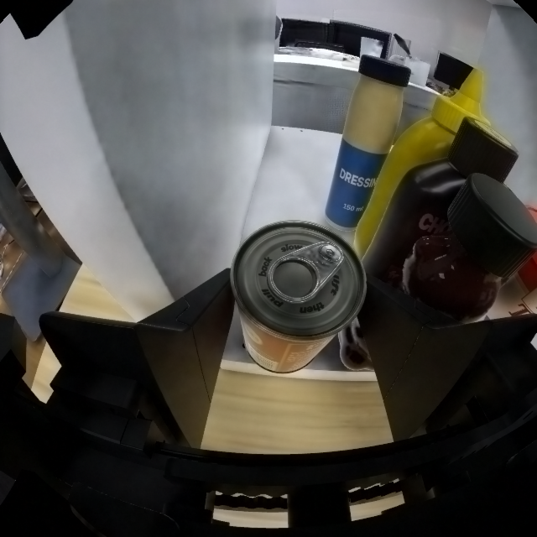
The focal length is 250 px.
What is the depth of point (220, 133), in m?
0.121
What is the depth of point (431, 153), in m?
0.113
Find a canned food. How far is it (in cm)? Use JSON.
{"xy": [315, 283], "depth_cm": 9.7}
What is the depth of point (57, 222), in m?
0.061
